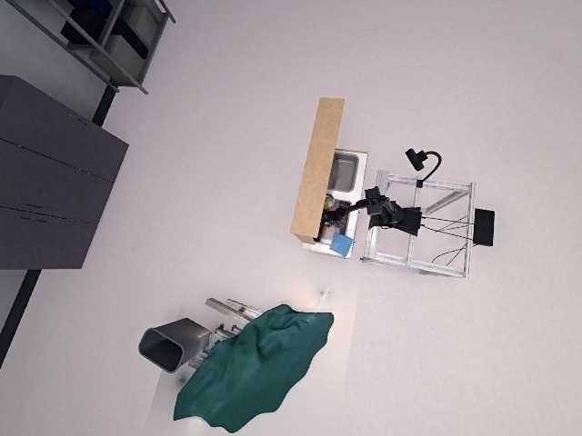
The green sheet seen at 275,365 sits 1.53 meters from the camera.
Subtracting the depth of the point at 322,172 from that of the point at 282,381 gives 0.62 meters.
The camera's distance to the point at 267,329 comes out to 1.59 meters.
